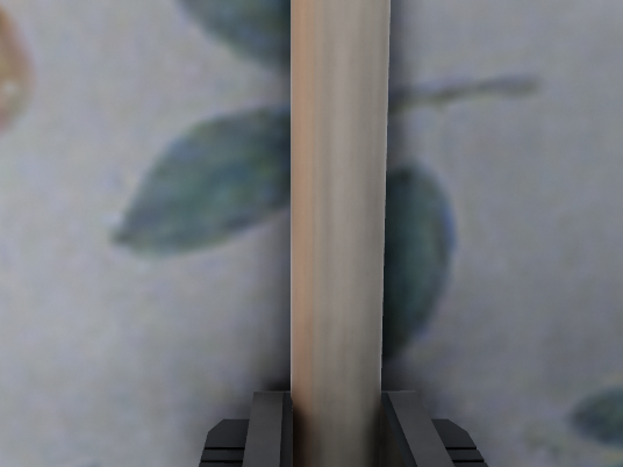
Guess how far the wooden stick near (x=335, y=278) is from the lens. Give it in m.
0.108 meters

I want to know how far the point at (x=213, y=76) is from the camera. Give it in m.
0.119 meters

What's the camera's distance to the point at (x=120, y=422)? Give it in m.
0.128 meters

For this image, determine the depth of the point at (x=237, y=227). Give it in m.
0.123 meters

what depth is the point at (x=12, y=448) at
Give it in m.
0.129 meters

